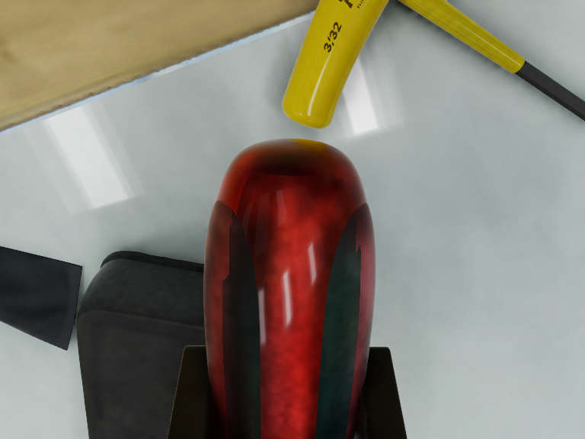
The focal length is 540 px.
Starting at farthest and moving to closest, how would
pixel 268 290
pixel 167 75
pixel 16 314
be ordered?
pixel 16 314, pixel 167 75, pixel 268 290

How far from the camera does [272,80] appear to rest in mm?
148

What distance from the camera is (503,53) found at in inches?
5.25

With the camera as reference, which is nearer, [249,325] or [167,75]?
[249,325]

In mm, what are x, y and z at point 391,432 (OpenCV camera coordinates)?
(18, 39, 100)

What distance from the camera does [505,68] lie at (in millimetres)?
137

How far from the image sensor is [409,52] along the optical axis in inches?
5.56

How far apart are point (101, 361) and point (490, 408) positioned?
0.448 feet

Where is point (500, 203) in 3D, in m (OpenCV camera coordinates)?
(0.061, -0.005, 0.159)

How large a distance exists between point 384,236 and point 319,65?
0.060 meters

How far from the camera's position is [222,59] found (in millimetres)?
146

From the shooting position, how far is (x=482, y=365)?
18.8 centimetres

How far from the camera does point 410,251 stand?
169 millimetres

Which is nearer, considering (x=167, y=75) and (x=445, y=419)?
(x=167, y=75)

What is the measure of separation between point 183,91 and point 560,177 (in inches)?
4.30

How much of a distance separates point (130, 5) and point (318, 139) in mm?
62

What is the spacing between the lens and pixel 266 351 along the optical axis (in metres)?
0.094
